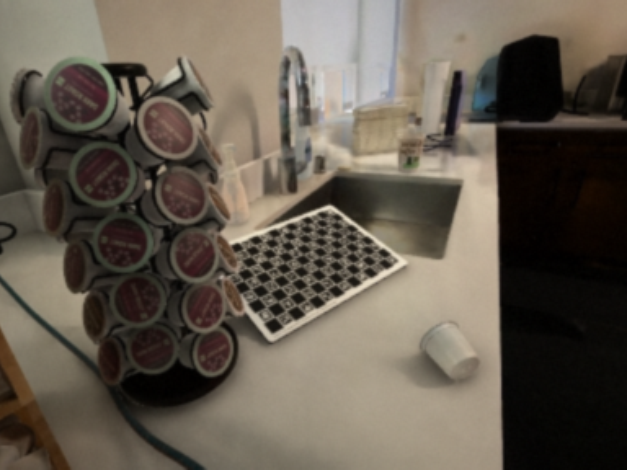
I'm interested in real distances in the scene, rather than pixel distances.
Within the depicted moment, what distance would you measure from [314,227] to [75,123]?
18.32 inches

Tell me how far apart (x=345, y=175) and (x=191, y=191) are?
0.972 meters

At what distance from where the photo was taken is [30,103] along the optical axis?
0.268m

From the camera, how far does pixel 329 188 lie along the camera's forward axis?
123.6 cm

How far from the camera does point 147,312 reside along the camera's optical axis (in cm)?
30.0

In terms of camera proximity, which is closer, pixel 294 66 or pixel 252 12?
pixel 294 66

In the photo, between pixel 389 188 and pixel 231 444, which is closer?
pixel 231 444

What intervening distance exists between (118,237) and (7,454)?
0.195 m

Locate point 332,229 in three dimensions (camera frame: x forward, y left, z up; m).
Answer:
(0.664, -0.033, 0.011)

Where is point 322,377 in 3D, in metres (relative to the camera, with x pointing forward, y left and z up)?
(0.405, -0.009, -0.164)

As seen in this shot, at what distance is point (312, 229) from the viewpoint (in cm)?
65.3

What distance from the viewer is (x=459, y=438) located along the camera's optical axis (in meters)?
0.343

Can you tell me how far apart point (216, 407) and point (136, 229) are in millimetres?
214

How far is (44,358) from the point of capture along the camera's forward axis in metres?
0.427

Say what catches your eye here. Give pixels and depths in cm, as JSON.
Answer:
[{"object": "translucent pump bottle", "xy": [240, 208], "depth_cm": 80.7}]

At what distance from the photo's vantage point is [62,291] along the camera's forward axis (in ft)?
1.872

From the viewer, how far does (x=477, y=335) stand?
471 millimetres

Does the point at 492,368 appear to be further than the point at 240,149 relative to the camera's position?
No
